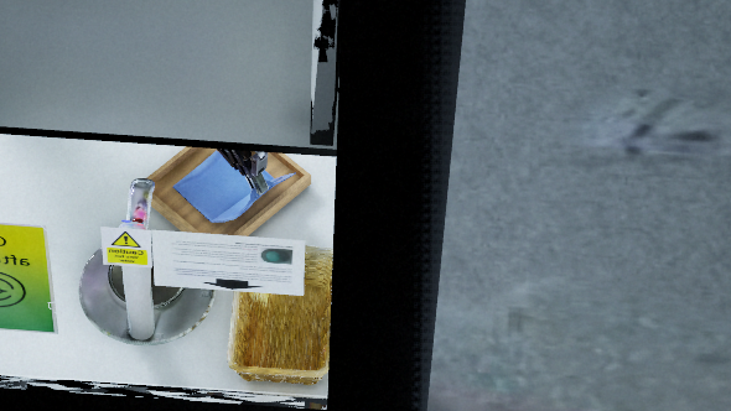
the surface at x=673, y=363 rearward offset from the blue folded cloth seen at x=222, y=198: 0.9m.
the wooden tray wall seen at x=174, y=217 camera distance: 4.5m.
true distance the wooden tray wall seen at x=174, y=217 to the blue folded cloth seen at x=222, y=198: 0.1m.
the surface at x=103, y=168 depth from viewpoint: 4.6m.
